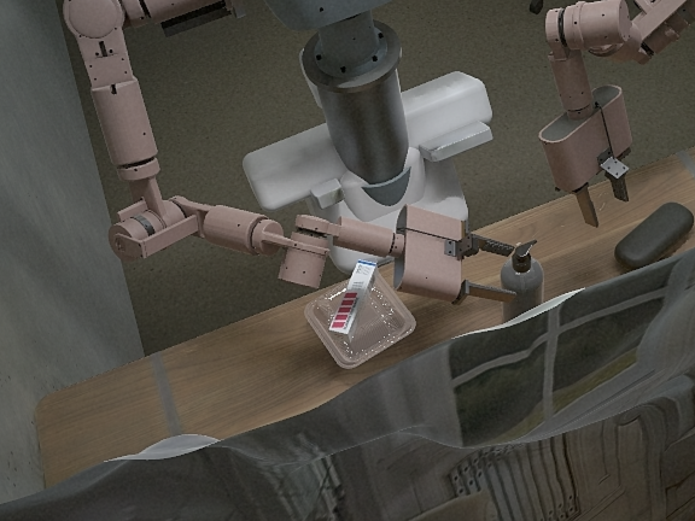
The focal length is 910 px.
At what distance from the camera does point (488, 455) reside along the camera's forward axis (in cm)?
86.0

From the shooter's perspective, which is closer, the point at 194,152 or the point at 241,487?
the point at 241,487

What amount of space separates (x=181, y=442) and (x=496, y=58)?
2798 mm

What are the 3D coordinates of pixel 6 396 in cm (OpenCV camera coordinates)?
(-56.4, 22.5, 153.3)

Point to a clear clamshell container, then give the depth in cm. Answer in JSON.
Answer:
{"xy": [378, 323], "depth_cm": 150.9}

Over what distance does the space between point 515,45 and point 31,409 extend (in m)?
2.188

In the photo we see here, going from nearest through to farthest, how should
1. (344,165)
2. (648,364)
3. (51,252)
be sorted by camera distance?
(648,364) < (344,165) < (51,252)

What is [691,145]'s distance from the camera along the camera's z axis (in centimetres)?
280.5

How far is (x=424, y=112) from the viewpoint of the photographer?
1.858 metres

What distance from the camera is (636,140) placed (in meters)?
2.852

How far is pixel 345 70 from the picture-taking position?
1639mm

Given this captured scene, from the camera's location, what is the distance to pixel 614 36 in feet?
3.966

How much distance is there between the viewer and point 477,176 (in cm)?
287.4

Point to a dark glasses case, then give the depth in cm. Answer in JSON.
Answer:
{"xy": [664, 238], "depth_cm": 155.5}

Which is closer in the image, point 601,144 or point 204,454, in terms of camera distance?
point 204,454

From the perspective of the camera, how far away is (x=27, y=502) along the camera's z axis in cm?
51.3

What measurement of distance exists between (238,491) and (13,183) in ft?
5.327

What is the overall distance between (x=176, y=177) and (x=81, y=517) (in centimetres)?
257.9

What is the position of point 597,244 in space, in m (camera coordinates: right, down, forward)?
(0.449, -0.029, 1.616)
